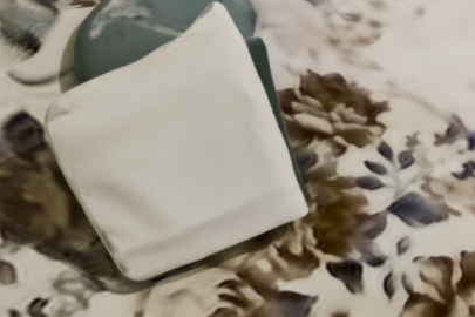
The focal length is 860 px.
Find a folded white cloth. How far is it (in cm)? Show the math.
Location: (180, 181)
Edge pixels: (70, 187), (270, 104)
Span in the image = √((270 − 70)² + (187 − 104)²) = 217 px
Physical span ≈ 25.2 cm
Depth = focal length × physical span / span in the image = 860 × 25.2 / 217 = 99.9 cm
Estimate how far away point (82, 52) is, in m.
1.11
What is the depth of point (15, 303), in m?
0.98
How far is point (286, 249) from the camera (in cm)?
101.2
